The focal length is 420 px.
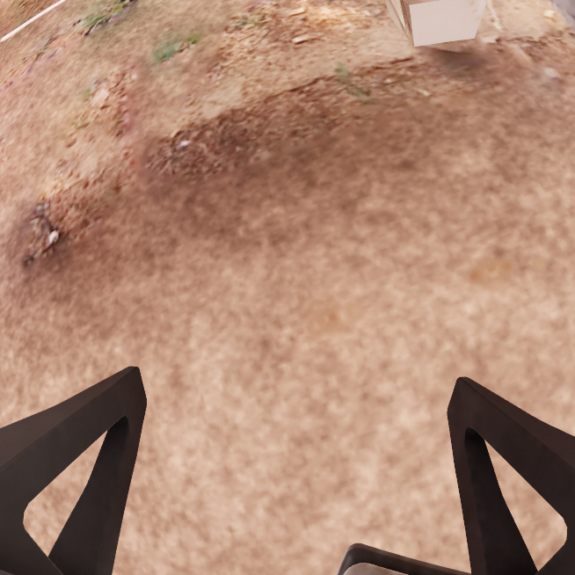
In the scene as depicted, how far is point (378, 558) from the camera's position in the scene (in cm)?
66.0

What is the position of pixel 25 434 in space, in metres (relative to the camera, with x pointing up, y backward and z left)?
(-0.026, -0.064, 0.048)

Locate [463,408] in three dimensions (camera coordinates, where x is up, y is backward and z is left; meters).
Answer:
(-0.032, -0.103, -0.047)

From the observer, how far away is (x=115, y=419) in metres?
0.094

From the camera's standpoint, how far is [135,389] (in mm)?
109

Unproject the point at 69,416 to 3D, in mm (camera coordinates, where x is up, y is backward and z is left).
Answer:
(-25, -74, 44)

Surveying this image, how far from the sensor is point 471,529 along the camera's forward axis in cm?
8.8

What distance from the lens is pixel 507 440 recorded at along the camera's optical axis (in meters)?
0.078

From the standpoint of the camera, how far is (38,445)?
0.062 m

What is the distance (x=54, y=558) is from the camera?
0.077 metres

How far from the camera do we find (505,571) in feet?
0.248

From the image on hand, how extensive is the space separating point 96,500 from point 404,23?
49.69 inches

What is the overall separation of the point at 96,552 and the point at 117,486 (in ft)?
0.060

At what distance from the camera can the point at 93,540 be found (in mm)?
82

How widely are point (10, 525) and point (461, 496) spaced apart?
4.14 inches
